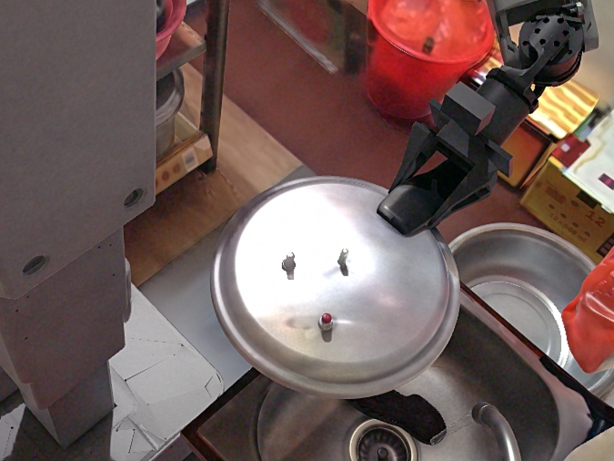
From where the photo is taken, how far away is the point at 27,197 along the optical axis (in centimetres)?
63.5

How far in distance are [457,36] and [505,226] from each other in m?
0.792

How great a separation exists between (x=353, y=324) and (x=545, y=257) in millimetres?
851

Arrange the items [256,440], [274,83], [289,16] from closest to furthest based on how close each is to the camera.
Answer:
[256,440] → [274,83] → [289,16]

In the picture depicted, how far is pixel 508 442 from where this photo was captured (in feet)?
2.290

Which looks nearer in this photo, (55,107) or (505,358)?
(55,107)

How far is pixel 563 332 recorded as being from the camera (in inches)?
57.52

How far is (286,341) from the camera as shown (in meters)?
0.715

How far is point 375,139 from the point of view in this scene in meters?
2.214

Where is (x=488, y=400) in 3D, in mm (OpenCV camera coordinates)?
(271, 254, 1163)

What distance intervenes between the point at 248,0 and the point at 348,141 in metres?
0.604

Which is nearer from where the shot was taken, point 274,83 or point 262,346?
point 262,346

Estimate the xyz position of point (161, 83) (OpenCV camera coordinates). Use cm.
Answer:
(-32.6, -32.9, 173.5)

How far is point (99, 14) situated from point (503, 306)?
109.4 centimetres

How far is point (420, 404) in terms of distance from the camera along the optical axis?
3.749 feet

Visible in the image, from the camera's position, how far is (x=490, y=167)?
776 mm

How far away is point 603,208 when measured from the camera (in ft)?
6.274
